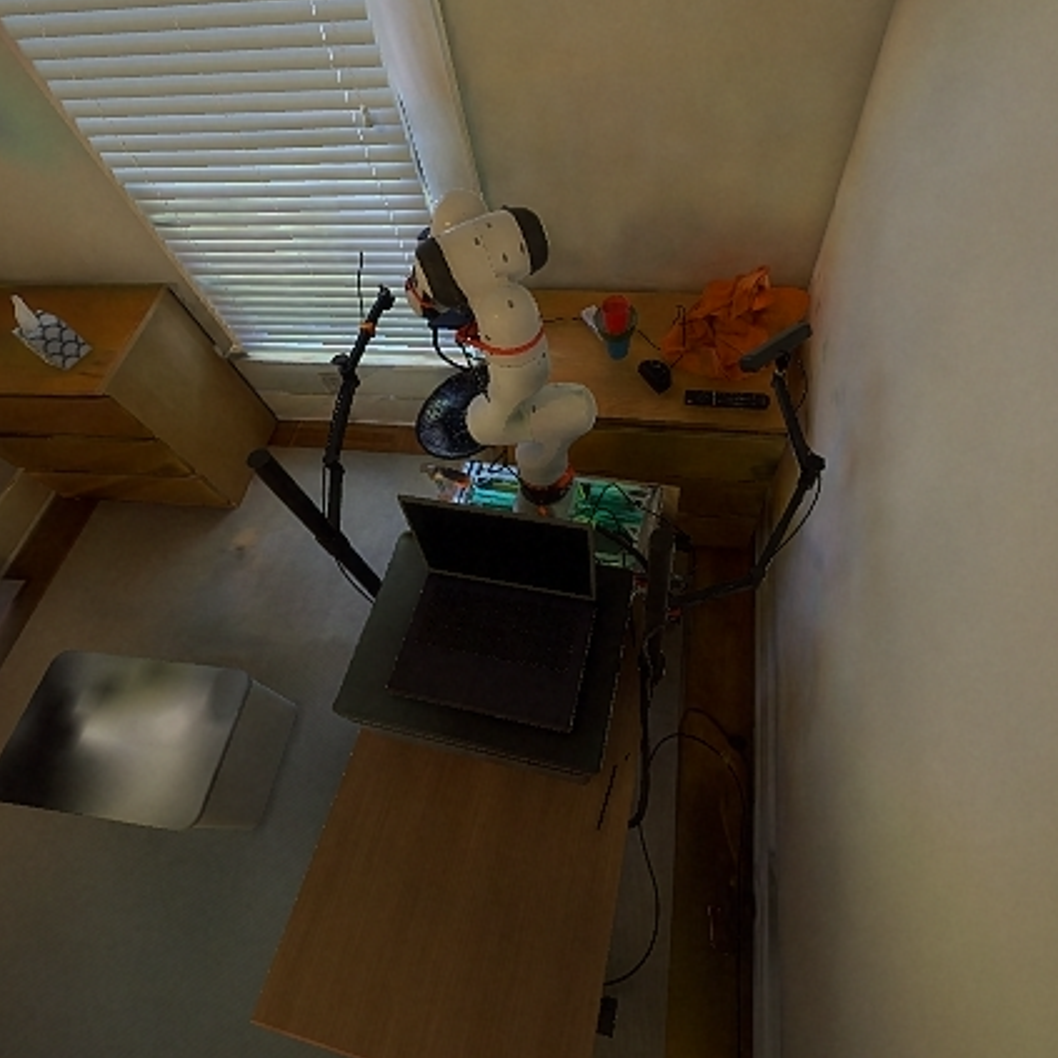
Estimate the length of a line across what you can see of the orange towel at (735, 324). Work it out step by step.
Real size: about 29.7 cm
Edge pixels: (694, 374), (770, 283)
Size in the image = sqrt((770 - 694)^2 + (374 - 283)^2) = 119 px
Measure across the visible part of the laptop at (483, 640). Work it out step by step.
Real size: about 37.3 cm
Edge pixels: (473, 712), (503, 510)
Size in the image = sqrt((503 - 473)^2 + (712 - 510)^2) = 204 px
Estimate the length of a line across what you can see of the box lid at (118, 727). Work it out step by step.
Real size: about 42.7 cm
Edge pixels: (104, 817), (130, 658)
Size in the image = sqrt((130 - 104)^2 + (817 - 658)^2) = 161 px
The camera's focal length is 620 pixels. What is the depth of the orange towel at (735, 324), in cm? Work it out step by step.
Distance from the camera = focal length * real size / size in the image = 620 * 29.7 / 119 = 154.7 cm
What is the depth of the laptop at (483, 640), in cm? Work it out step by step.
Distance from the camera = focal length * real size / size in the image = 620 * 37.3 / 204 = 113.4 cm
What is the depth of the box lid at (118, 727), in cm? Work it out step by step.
Distance from the camera = focal length * real size / size in the image = 620 * 42.7 / 161 = 164.4 cm
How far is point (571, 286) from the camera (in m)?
1.929
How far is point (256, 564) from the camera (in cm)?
239.4
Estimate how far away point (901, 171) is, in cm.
109.0
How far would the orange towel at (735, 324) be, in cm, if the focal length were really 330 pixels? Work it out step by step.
Distance from the camera = focal length * real size / size in the image = 330 * 29.7 / 119 = 82.4 cm
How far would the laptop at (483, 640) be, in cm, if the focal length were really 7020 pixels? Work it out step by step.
Distance from the camera = focal length * real size / size in the image = 7020 * 37.3 / 204 = 1283.6 cm
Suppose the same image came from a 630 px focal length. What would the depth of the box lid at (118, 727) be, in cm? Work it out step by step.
Distance from the camera = focal length * real size / size in the image = 630 * 42.7 / 161 = 167.1 cm
